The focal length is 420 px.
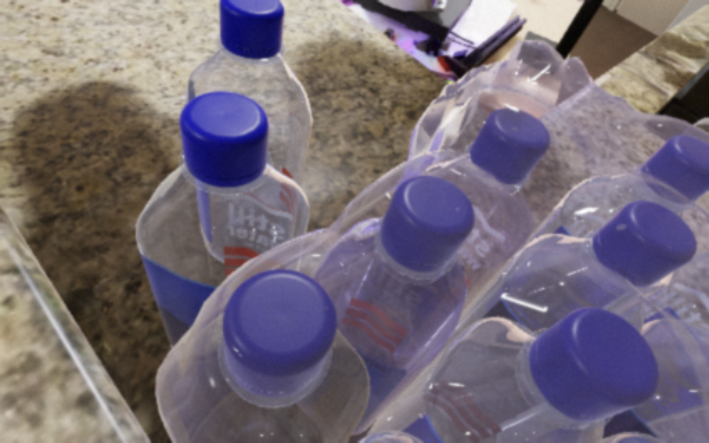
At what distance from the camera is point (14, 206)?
302mm

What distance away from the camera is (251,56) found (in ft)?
0.643

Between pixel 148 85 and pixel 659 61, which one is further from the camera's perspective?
pixel 659 61

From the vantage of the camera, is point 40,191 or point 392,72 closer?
point 40,191

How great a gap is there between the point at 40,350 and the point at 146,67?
14.28 inches

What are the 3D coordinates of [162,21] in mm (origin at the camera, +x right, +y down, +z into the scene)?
(-219, -229, 483)

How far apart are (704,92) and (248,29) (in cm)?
111.7

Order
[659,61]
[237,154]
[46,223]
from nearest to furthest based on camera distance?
1. [237,154]
2. [46,223]
3. [659,61]

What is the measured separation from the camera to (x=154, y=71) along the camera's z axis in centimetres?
42.6

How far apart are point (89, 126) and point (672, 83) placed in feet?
2.644

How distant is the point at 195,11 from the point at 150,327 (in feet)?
1.331

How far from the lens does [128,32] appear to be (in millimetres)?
457

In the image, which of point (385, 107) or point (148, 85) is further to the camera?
point (385, 107)

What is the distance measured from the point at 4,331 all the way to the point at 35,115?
0.954 ft

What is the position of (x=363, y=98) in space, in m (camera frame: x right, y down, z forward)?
(0.010, -0.137, 0.471)

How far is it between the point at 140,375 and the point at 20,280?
0.118m

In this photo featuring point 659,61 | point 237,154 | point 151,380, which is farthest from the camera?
point 659,61

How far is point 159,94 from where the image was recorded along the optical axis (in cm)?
40.6

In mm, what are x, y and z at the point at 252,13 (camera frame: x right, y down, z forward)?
(-44, -91, 183)

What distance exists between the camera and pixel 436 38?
2.602 ft

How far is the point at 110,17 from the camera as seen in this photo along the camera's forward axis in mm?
467

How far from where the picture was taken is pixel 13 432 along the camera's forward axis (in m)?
0.128

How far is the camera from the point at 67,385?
139mm
